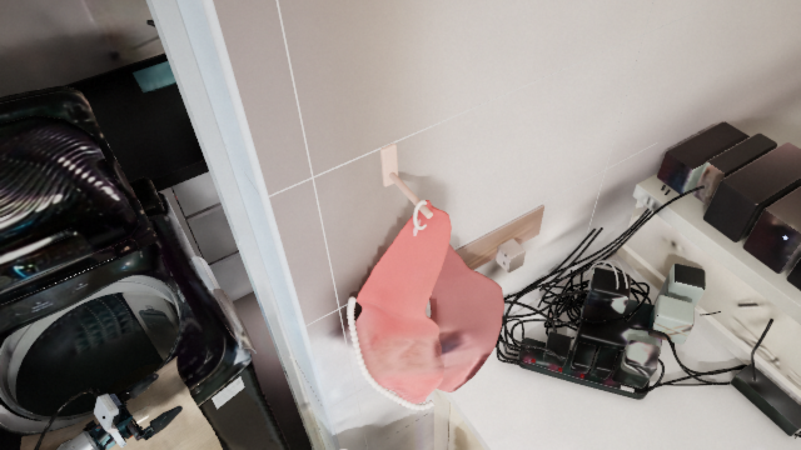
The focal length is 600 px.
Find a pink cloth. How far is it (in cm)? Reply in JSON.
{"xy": [433, 273], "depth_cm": 88.9}
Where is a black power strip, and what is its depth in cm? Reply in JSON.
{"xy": [536, 359], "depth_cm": 128.5}
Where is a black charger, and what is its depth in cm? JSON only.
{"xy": [767, 403], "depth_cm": 119.3}
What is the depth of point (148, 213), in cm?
154.4
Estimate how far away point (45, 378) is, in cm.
165.0
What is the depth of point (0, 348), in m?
1.452
